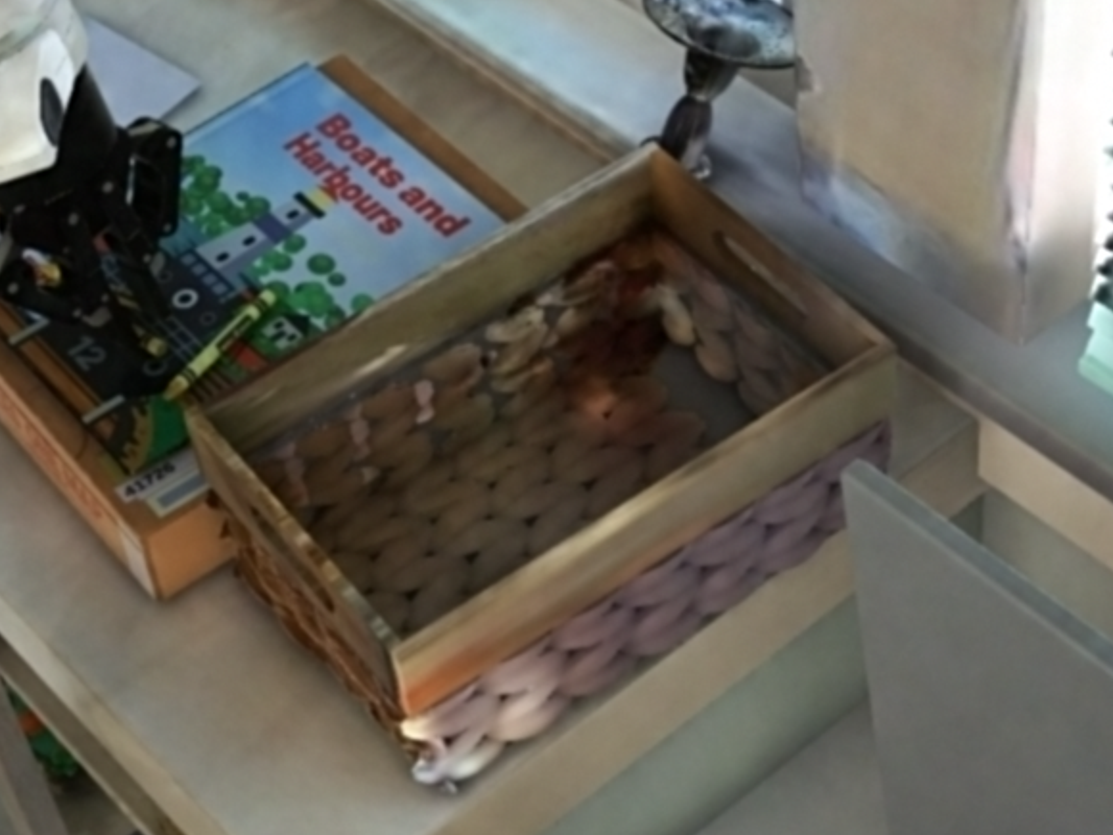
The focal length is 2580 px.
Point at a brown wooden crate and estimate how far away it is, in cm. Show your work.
Position in the image: (388, 557)
Opposite edges: (284, 626), (813, 276)
Size in the image = √((813 − 284)² + (626 − 276)²) = 634 px
Real size ≈ 31.5 cm
Distance = focal length × real size / size in the image = 2580 × 31.5 / 634 = 128.2 cm
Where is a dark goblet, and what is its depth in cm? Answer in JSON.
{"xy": [691, 118], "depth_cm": 138.2}
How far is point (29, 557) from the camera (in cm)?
139.7
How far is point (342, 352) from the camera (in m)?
1.303
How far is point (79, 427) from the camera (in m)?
1.379
